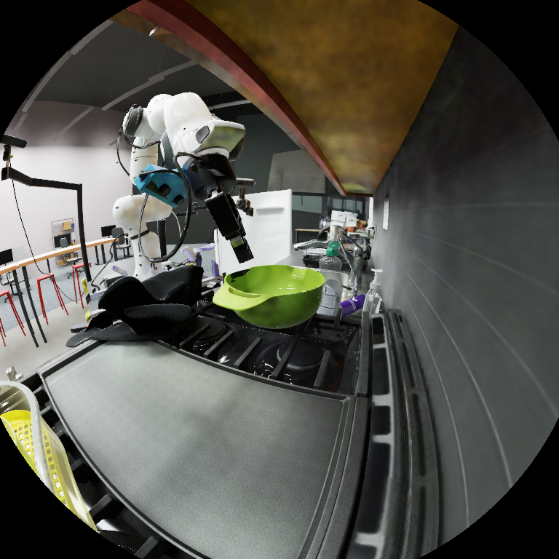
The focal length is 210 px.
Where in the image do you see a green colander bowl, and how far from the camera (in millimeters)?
(279, 296), 306 millimeters

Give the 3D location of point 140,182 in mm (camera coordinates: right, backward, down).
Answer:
(-195, -237, -137)

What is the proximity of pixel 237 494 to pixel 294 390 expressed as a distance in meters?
0.147

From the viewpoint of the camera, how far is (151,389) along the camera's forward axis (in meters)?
0.225

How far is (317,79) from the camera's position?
232mm

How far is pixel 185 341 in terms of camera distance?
334 mm

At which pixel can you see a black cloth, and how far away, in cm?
(164, 295), 35.0 cm

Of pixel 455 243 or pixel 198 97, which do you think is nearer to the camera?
pixel 455 243

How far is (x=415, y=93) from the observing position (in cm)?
20.7

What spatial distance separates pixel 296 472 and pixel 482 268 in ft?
0.818

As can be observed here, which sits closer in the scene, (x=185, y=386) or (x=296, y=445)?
(x=296, y=445)

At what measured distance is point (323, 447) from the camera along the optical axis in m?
0.163

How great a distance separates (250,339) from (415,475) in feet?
1.366

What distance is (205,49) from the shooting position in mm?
123

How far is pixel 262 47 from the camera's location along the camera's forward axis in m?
0.157

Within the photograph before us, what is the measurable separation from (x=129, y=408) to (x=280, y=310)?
25.3cm

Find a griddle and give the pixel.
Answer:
(228, 480)

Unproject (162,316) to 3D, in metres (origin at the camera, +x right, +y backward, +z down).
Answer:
(-0.173, -0.283, 0.056)

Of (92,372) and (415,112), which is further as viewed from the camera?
(415,112)

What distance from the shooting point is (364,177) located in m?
1.034

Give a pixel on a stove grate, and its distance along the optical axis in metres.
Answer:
(301, 332), 0.369 metres
